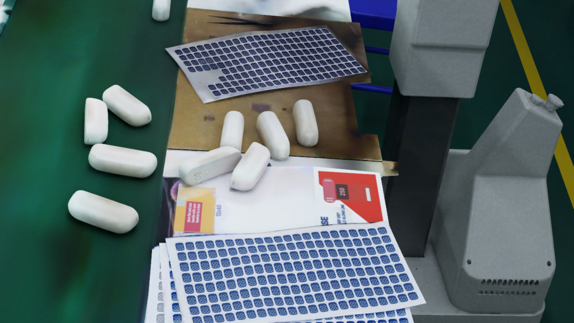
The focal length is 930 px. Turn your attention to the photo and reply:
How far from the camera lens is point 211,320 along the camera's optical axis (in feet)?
4.04

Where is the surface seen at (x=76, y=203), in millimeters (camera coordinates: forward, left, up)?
(1371, 312, -63)

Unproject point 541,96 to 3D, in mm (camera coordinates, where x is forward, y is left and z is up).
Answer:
(3349, -917, 234)

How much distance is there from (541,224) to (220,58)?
819mm

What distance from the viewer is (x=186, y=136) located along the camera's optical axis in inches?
62.39

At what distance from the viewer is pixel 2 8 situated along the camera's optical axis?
188.3 centimetres

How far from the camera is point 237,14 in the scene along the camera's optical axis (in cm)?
196.3

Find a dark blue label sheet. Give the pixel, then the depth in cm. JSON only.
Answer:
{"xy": [317, 63], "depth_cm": 182.6}

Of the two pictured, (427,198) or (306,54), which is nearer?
(306,54)

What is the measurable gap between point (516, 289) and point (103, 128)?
39.42 inches

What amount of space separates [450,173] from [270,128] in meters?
0.76

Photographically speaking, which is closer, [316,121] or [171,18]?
[316,121]

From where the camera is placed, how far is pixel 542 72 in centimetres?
349.7

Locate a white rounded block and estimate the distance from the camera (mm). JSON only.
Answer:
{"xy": [249, 163], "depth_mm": 1475}

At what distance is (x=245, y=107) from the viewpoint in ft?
5.49

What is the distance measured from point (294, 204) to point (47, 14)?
0.76m

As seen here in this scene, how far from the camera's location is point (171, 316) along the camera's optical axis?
1234 mm

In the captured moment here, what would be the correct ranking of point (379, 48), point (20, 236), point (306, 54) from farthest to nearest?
point (379, 48) → point (306, 54) → point (20, 236)

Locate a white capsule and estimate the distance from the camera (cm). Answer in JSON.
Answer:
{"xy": [222, 157], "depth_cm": 148.4}

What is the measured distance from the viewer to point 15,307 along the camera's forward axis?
4.047ft
